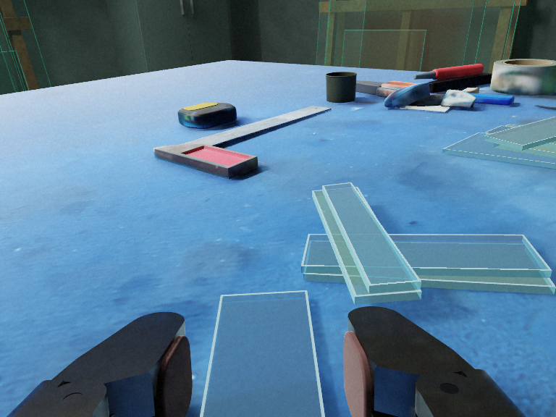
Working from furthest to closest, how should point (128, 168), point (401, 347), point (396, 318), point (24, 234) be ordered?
point (128, 168)
point (24, 234)
point (396, 318)
point (401, 347)

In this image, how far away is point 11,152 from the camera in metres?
0.56

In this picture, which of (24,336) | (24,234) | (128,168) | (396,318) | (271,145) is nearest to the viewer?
(396,318)

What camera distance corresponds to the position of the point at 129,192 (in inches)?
16.23

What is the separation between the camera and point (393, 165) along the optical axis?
447 millimetres

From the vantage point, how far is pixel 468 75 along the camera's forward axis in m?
0.82

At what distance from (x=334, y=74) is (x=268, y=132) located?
0.25 metres

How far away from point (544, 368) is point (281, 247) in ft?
0.55

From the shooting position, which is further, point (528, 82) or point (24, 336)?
point (528, 82)

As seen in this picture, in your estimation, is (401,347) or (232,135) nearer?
(401,347)

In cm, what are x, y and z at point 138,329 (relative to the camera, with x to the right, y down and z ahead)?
(-5.2, 4.5, 16.4)

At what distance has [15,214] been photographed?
37.9 centimetres

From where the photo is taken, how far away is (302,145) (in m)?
0.53

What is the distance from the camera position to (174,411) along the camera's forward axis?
0.487 feet

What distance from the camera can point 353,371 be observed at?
151 mm

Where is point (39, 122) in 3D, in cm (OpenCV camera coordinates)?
(-38.8, -13.9, 70.9)

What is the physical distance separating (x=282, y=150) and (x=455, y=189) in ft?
0.67

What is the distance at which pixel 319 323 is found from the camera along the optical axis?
23.1 centimetres

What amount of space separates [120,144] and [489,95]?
557mm

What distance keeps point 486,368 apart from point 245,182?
276 mm

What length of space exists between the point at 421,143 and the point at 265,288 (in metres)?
0.33

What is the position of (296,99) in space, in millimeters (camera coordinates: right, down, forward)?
(33, -196, 784)

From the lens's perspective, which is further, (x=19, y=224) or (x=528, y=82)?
(x=528, y=82)
